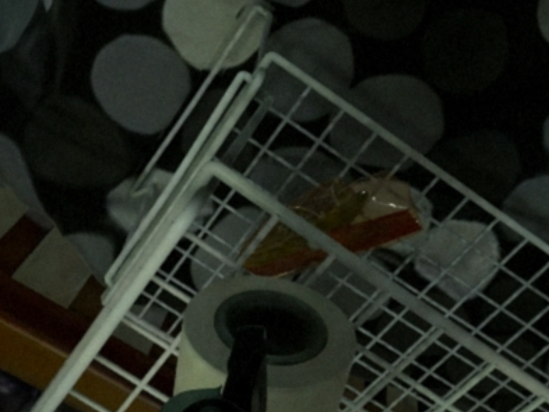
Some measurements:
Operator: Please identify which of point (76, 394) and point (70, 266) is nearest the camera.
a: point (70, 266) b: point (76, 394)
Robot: b: point (76, 394)
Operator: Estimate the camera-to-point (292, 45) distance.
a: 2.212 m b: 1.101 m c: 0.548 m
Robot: c: 0.548 m
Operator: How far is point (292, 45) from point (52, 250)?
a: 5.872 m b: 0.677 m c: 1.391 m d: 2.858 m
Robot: c: 1.391 m
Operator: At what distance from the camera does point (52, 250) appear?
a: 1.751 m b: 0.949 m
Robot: a: 1.751 m
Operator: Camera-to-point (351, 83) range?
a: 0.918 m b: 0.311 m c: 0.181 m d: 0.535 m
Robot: d: 0.535 m
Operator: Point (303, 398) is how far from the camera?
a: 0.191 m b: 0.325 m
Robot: a: 0.191 m
